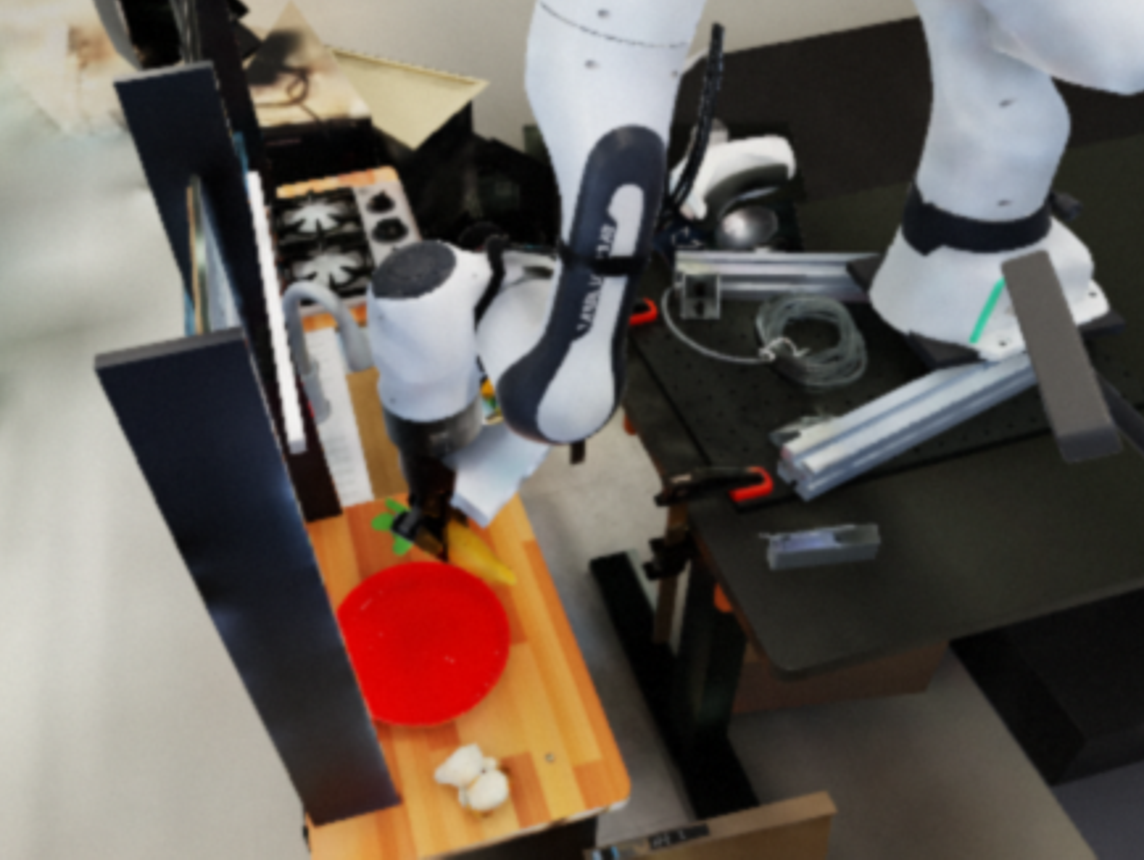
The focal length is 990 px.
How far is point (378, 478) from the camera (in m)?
1.294
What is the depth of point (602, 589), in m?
1.643
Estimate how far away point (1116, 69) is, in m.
0.733
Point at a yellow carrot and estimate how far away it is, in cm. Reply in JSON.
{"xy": [481, 565], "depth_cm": 96.3}
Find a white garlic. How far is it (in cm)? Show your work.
Pixel: (491, 782)
Edge pixels: (453, 754), (500, 801)
Size in the image = √((500 - 453)² + (801 - 754)²) = 66 px
Actual size ≈ 5.5 cm
Depth = focal length · actual size / size in the image = 990 · 5.5 / 66 = 82.5 cm
